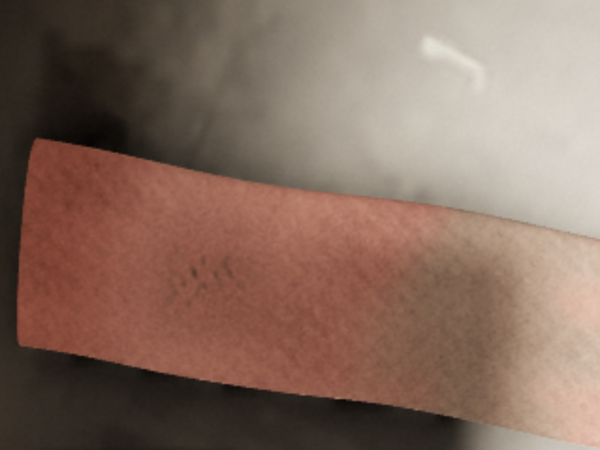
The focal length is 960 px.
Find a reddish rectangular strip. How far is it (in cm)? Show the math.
Pixel: (448, 273)
Edges: (320, 396), (355, 196)
Size in the image = √((355 - 320)² + (396 - 196)²) = 203 px
Actual size ≈ 2.8 cm
Depth = focal length × actual size / size in the image = 960 × 2.8 / 203 = 13.2 cm
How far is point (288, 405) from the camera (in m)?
0.139
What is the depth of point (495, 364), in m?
0.129
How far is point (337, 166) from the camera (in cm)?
13.2
